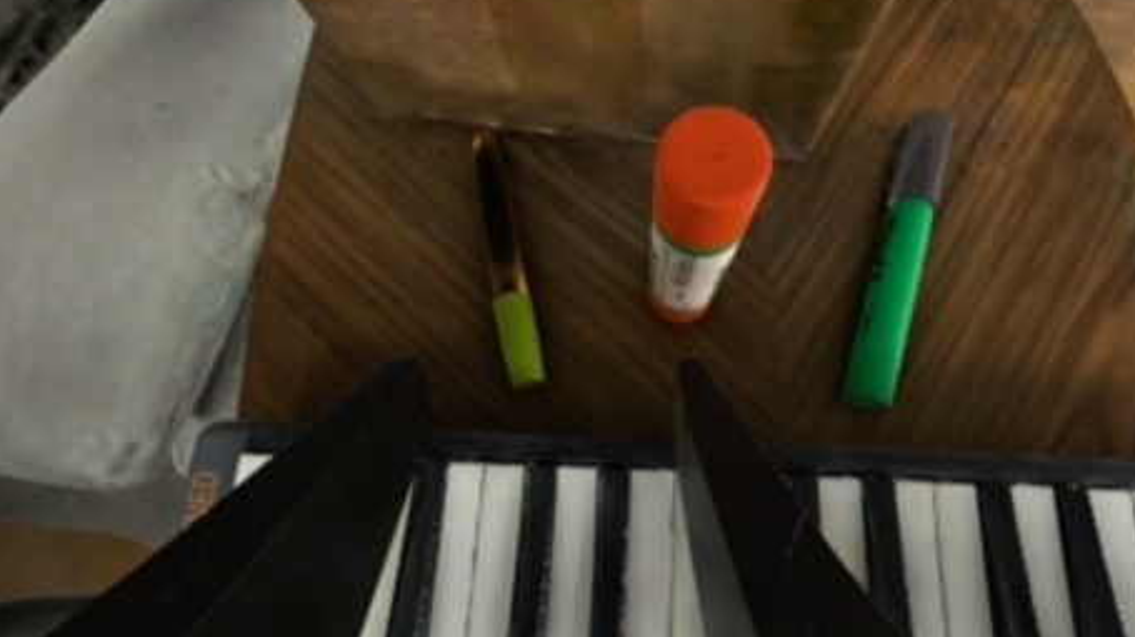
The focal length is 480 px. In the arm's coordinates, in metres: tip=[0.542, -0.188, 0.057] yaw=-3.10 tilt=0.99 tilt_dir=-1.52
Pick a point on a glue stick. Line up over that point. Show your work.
Glue stick: at (673, 281)
Going straight down, the gripper lands at: (598, 410)
Gap right in the image ≈ 0.028 m
Gap up in the image ≈ 0.037 m
Image right, in the arm's axes = (cos(yaw), sin(yaw)) = (cos(-3.10), sin(-3.10)) = (-0.999, -0.042)
Image up, in the arm's axes = (-sin(yaw), cos(yaw)) = (0.042, -0.999)
Move = gap right · image right + gap up · image up = 0.028 · (-0.999, -0.042) + 0.037 · (0.042, -0.999) = (-0.026, -0.038) m
New position = tip + move = (0.542, -0.188) + (-0.026, -0.038) = (0.516, -0.226) m
Length of the move = √((-0.026)² + (-0.038)²) = 0.046 m
Lined up already (within 0.02 m)? 0.046 ≥ 0.02, so no
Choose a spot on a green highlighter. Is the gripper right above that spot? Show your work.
Green highlighter: at (891, 318)
Going straight down, the gripper lands at: (598, 410)
Gap right in the image ≈ 0.110 m
Gap up in the image ≈ 0.032 m
Image right, in the arm's axes = (cos(yaw), sin(yaw)) = (cos(-3.10), sin(-3.10)) = (-0.999, -0.042)
Image up, in the arm's axes = (-sin(yaw), cos(yaw)) = (0.042, -0.999)
Move = gap right · image right + gap up · image up = 0.110 · (-0.999, -0.042) + 0.032 · (0.042, -0.999) = (-0.109, -0.037) m
New position = tip + move = (0.542, -0.188) + (-0.109, -0.037) = (0.433, -0.225) m
Length of the move = √((-0.109)² + (-0.037)²) = 0.115 m
Lined up (within 0.02 m)? 0.115 ≥ 0.02, so no
